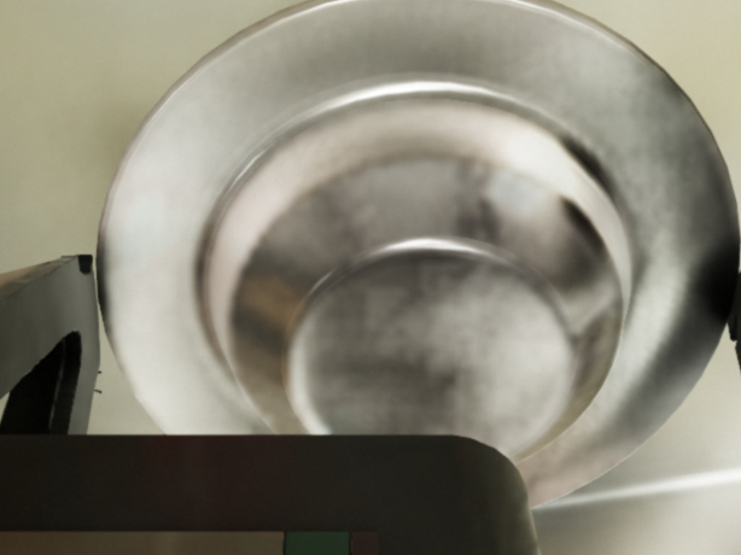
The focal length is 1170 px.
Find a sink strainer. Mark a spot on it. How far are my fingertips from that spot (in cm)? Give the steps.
Where the fingertips would meet: pixel (417, 296), depth ≈ 15.9 cm
Sink strainer: pixel (531, 247), depth ≈ 13.8 cm
Ahead = object depth − fingertip depth = 13.8 − 15.9 = -2.1 cm
Right of the fingertips ≈ 1.2 cm
Down from the fingertips ≈ -0.9 cm
Distance = √(ahead² + right² + down²) = √((-2.1)² + 1.2² + (-0.9)²) = 2.6 cm
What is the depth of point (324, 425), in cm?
14.6
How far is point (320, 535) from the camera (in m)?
0.068
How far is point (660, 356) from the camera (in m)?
0.163
